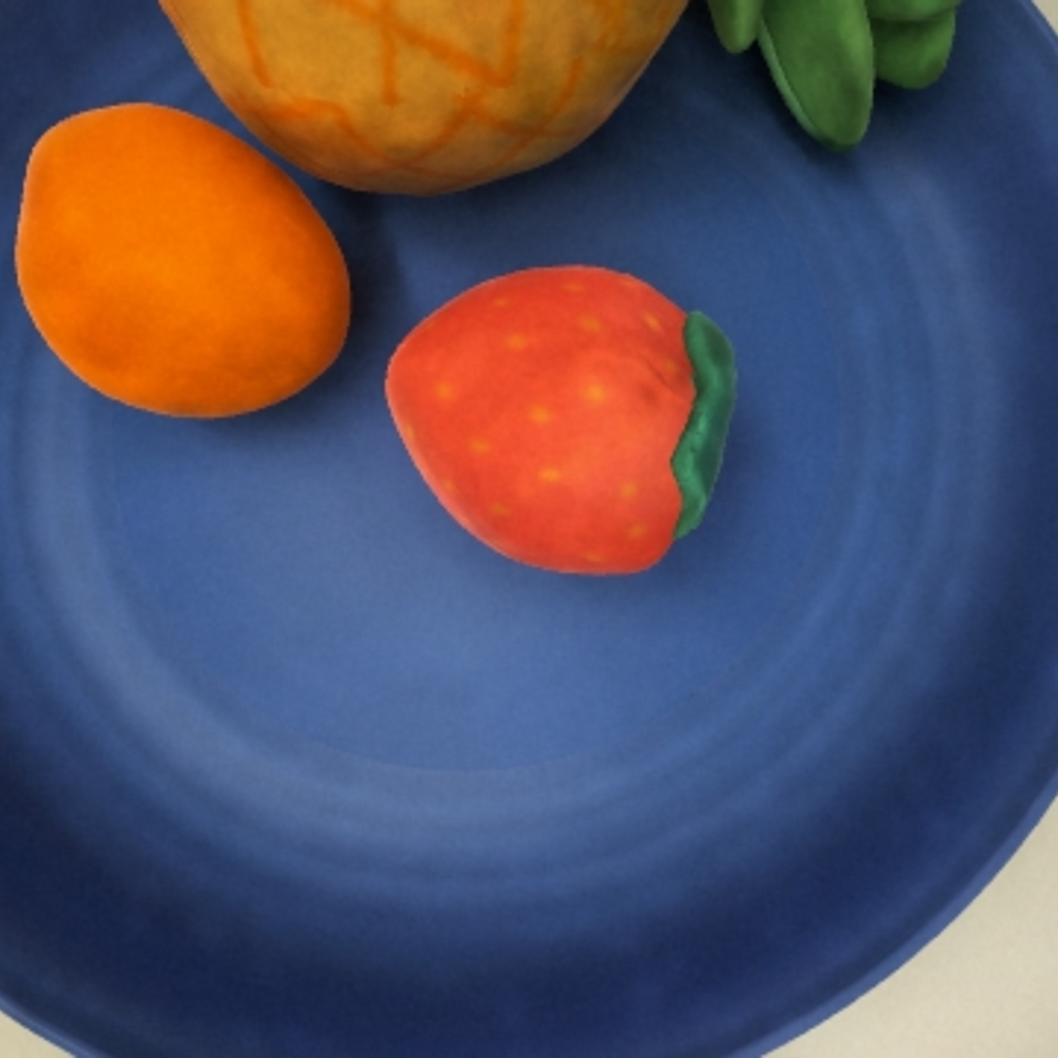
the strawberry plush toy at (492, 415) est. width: 0.050 meters.
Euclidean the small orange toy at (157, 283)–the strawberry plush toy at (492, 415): 0.061 meters.
